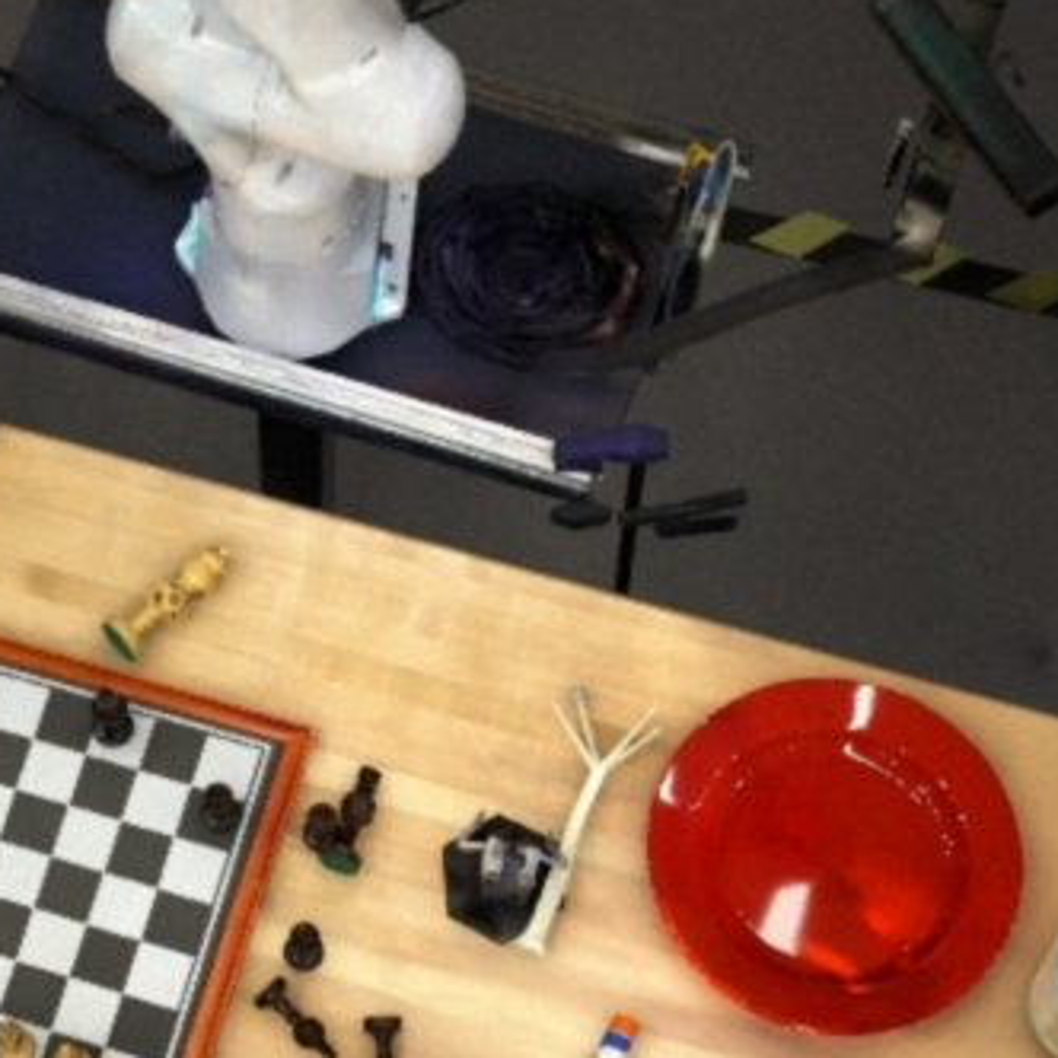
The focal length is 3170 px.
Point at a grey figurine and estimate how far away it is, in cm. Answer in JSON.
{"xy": [505, 893], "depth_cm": 219.9}
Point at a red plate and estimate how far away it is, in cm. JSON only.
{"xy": [823, 874], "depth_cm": 221.7}
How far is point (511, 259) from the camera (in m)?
2.506
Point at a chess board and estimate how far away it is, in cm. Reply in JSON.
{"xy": [71, 871], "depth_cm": 223.4}
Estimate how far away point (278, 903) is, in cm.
223.8
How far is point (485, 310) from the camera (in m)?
2.448
